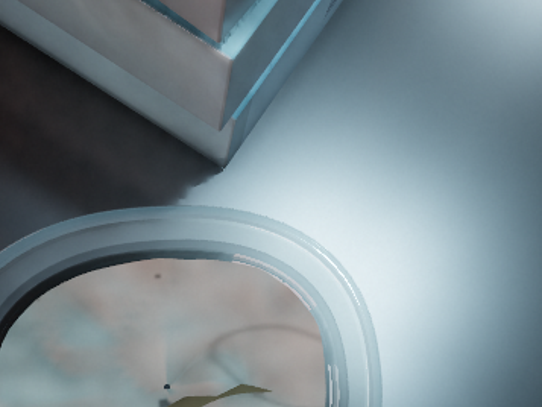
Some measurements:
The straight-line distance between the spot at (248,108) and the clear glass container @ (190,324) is 9.5 cm.
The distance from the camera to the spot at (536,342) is 35.5 cm.
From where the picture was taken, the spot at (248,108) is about 31.4 cm away.
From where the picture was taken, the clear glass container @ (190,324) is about 32.1 cm away.
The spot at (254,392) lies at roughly 31.8 cm from the camera.
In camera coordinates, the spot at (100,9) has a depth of 26.0 cm.
